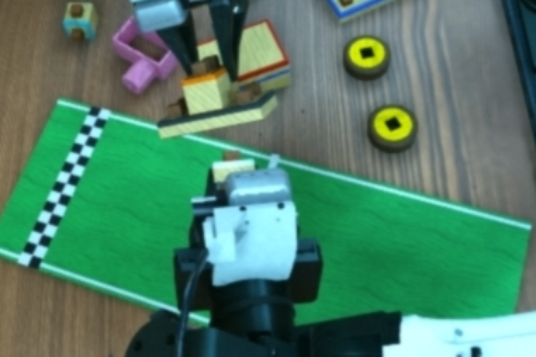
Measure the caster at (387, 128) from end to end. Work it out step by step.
True size ≈ 5.1 cm
Opposite edges: (367, 128), (417, 128)
Apparent size = 417 - 367 = 50 px
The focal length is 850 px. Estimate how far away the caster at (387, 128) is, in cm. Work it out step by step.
Depth = focal length * true size / apparent size = 850 * 5.1 / 50 = 86.7 cm
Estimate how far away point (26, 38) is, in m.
1.057
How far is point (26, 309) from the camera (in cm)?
87.5
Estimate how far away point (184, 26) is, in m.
0.781
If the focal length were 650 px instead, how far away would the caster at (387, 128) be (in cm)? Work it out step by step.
Depth = focal length * true size / apparent size = 650 * 5.1 / 50 = 66.3 cm
